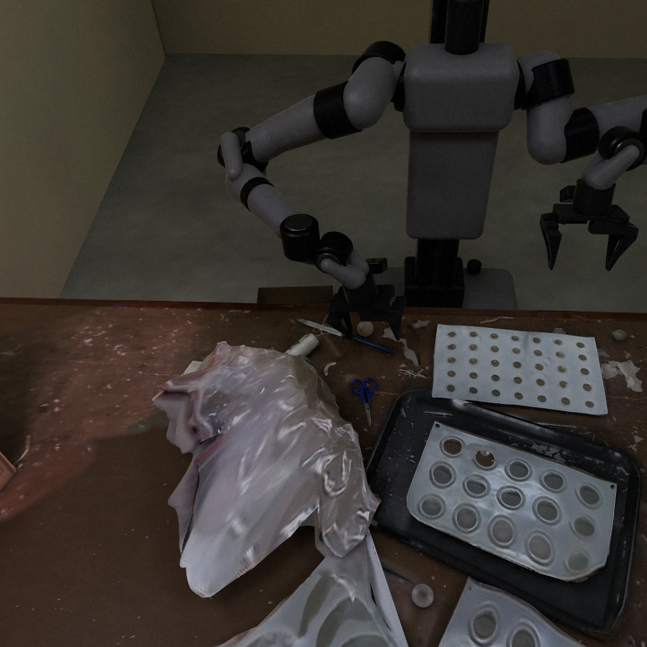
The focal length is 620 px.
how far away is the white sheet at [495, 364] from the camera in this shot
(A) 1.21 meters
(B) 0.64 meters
(A)
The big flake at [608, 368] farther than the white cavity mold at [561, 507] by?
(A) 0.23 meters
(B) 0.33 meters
(A)
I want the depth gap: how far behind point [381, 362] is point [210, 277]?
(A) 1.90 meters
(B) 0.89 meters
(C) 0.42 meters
(B)
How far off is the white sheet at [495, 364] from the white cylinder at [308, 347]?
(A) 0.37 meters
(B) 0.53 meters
(A)
